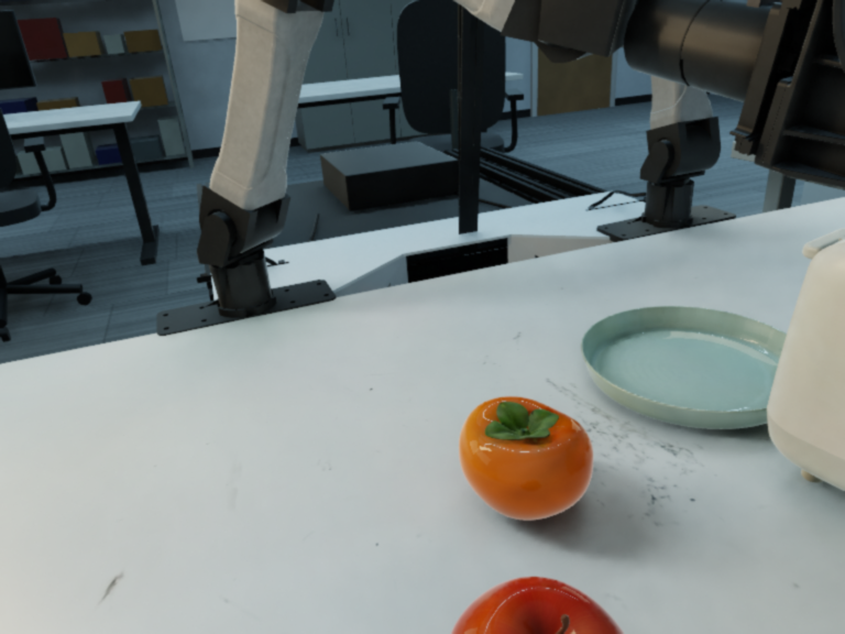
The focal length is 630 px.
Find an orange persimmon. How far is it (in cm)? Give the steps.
Pixel: (507, 434)
Opposite edges: (462, 428), (586, 490)
Apparent size = √((586 - 462)² + (490 - 428)²) = 139 px
True size ≈ 8.3 cm
Depth = focal length × true size / apparent size = 630 × 8.3 / 139 = 37.6 cm
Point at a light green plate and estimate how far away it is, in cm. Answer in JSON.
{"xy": [710, 348], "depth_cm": 56.9}
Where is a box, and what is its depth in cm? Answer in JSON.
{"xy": [369, 176], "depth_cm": 120.2}
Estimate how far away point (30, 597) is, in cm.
37.0
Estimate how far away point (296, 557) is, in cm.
38.4
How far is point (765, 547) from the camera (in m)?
0.366
